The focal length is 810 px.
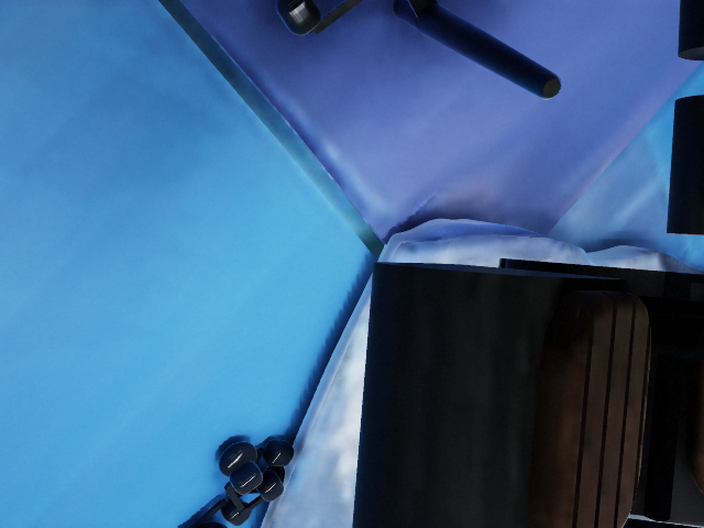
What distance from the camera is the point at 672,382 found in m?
0.07

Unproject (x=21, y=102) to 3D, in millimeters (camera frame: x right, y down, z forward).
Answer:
(-53, -26, 130)

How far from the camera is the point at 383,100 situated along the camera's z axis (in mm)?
164

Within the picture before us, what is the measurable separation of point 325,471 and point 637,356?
0.507 ft

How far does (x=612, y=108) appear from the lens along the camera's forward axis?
20.4 centimetres

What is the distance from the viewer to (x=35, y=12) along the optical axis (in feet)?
0.41

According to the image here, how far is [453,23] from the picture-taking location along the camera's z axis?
133 millimetres

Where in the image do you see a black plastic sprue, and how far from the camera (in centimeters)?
(540, 78), 11.1 centimeters

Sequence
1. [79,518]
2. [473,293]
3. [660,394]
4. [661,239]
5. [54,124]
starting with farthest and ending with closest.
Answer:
[661,239] → [79,518] → [54,124] → [660,394] → [473,293]

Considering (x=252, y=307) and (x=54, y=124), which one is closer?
(x=54, y=124)

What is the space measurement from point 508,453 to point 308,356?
0.493 feet

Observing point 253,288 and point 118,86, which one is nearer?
point 118,86

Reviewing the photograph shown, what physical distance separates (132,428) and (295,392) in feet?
0.14

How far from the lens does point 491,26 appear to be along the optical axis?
0.17 metres

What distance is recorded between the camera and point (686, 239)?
261 mm

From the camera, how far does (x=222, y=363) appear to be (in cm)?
18.2

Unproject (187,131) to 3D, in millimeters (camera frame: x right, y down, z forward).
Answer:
(-30, -24, 148)

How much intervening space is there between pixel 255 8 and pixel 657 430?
0.10 metres
